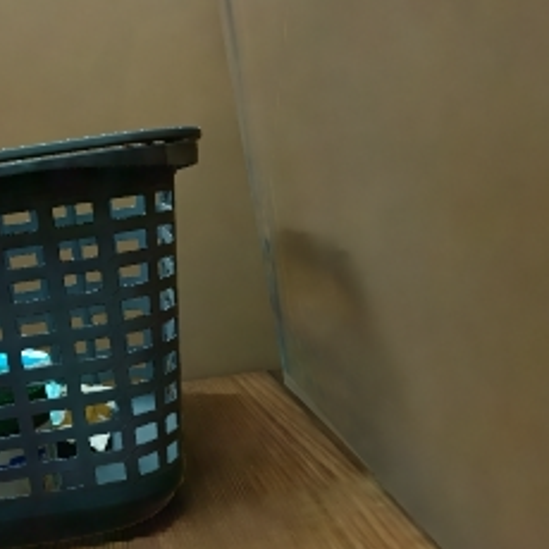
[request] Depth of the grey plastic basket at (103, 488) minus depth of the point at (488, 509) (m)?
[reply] 0.097 metres
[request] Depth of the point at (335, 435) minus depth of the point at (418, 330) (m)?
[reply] 0.238 metres
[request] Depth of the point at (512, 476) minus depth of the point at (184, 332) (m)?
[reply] -0.538 metres
